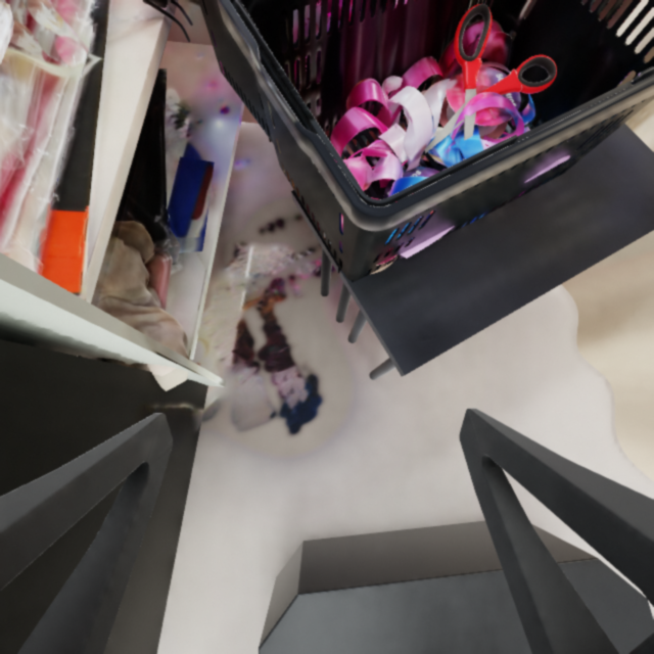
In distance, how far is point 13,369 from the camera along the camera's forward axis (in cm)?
28.8

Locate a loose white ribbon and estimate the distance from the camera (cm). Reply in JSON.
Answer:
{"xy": [416, 113], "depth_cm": 40.8}

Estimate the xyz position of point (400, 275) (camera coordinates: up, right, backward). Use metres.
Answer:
(0.073, 0.104, -0.447)

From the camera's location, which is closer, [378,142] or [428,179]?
[428,179]

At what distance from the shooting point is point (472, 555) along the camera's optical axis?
551 mm

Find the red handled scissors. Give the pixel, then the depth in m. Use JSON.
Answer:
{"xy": [467, 64], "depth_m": 0.425}

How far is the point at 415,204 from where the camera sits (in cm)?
24.2

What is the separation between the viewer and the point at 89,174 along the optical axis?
0.340 meters

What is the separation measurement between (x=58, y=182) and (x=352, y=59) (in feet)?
1.244

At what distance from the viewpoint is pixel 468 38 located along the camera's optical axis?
0.437 m

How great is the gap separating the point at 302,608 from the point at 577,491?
1.891ft

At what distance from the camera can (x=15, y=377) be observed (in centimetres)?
29.0

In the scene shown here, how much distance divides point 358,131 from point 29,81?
1.168 ft

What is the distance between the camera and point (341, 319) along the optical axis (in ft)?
2.687

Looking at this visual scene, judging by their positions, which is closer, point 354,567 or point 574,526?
point 574,526

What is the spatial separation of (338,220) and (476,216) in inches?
8.74

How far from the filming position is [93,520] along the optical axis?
41.6 centimetres

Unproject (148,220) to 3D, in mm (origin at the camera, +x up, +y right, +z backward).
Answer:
(196, -328, -580)

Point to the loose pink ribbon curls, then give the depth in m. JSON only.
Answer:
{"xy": [362, 117], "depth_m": 0.426}

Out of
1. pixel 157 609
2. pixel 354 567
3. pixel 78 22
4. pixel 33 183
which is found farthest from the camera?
pixel 157 609
